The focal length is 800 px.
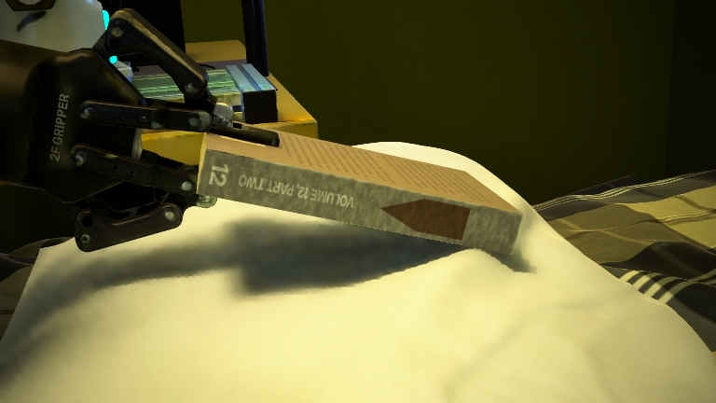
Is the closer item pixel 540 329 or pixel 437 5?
pixel 540 329

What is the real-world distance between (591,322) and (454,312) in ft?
0.239

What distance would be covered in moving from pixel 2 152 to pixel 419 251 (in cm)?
22.9

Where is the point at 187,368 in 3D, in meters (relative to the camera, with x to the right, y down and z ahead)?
(-0.077, 0.076, 0.363)

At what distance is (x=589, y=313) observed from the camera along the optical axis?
0.400m

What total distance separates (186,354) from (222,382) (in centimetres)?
3.9

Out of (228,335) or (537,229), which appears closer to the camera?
(228,335)

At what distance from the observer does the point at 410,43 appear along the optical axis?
2304mm

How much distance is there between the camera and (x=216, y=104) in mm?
436

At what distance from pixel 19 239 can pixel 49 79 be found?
6.277ft

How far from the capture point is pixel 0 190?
2.120 meters

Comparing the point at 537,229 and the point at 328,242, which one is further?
the point at 537,229

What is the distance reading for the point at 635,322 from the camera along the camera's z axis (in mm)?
409

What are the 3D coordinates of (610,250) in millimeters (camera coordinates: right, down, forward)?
(236, 46, 751)

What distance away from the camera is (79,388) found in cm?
35.7

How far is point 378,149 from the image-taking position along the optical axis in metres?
0.692

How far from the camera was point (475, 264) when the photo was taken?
0.417 m
